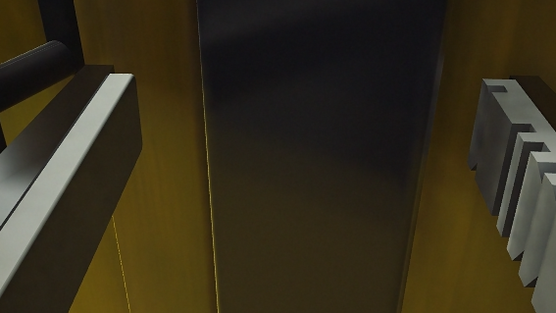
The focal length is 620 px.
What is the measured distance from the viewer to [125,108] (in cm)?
7.3

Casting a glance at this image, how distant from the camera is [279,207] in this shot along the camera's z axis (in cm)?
8.2

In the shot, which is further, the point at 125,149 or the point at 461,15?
the point at 461,15

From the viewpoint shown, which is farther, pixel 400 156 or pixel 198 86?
pixel 198 86

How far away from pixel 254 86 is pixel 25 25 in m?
0.102

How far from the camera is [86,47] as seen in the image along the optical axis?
0.453 feet

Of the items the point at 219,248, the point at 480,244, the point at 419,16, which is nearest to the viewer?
the point at 419,16

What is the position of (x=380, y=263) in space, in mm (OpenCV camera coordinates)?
(13, 13, 77)

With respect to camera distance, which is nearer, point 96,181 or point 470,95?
point 96,181

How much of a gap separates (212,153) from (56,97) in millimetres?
22

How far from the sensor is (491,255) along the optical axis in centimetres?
11.5

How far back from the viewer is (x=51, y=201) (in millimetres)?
53

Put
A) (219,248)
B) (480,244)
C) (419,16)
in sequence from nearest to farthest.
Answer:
(419,16) < (219,248) < (480,244)

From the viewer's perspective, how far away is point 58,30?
0.141 m

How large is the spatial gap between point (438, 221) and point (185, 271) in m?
0.073

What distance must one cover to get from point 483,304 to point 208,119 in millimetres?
73

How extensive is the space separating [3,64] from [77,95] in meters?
0.074

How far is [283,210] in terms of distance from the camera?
0.268ft

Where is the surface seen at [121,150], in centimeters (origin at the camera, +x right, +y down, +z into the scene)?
(-1.8, -0.1, 7.2)

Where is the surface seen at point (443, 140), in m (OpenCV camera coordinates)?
(0.029, -0.003, 0.108)

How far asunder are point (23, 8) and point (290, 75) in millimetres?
106

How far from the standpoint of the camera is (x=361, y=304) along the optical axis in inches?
3.26

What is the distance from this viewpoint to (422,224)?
120 mm
